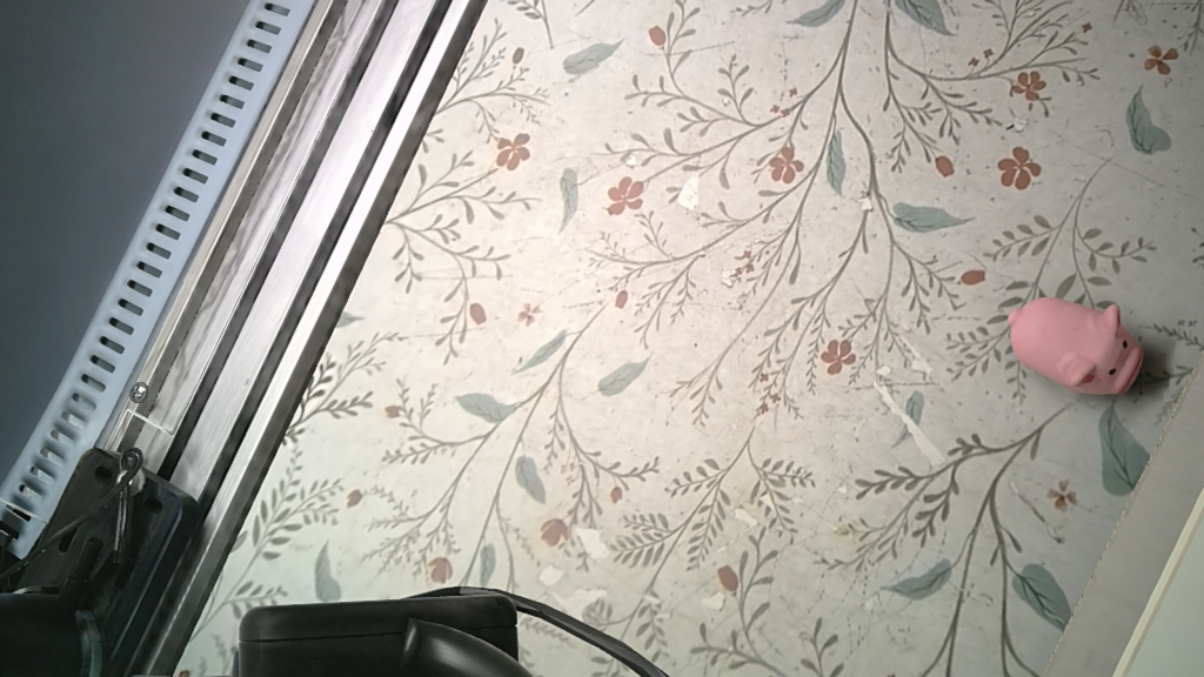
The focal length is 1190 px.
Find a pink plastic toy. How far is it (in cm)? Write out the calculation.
Location: (1058, 348)
Opposite edges: (1011, 338), (1142, 354)
Apparent size = √((1142 − 1011)² + (354 − 338)²) = 132 px
Actual size ≈ 4.6 cm
Depth = focal length × actual size / apparent size = 1190 × 4.6 / 132 = 41.5 cm
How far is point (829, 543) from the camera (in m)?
0.48
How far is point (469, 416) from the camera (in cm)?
54.7
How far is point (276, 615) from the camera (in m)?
0.23
